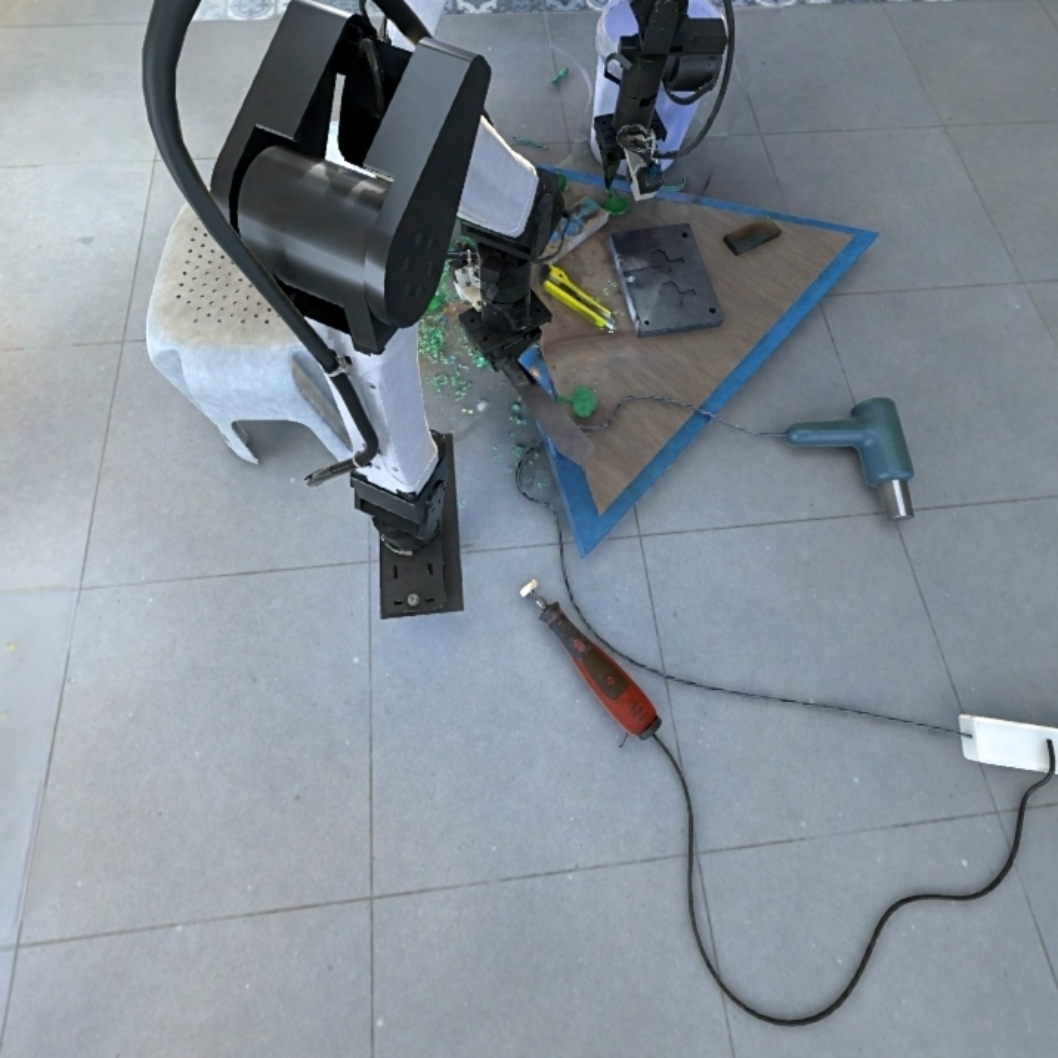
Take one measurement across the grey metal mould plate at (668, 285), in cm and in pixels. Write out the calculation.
Physical size ~ 14.5 cm
Edges: (623, 292), (704, 267)
Apparent size = sqrt((704 - 623)**2 + (292 - 267)**2) = 85 px
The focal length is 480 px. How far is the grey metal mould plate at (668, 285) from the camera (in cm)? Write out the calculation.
Distance from the camera = focal length * physical size / apparent size = 480 * 14.5 / 85 = 81.9 cm
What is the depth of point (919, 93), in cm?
103.7
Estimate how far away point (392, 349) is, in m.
0.27
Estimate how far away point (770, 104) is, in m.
1.01
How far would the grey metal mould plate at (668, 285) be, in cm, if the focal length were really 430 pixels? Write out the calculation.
Distance from the camera = focal length * physical size / apparent size = 430 * 14.5 / 85 = 73.4 cm
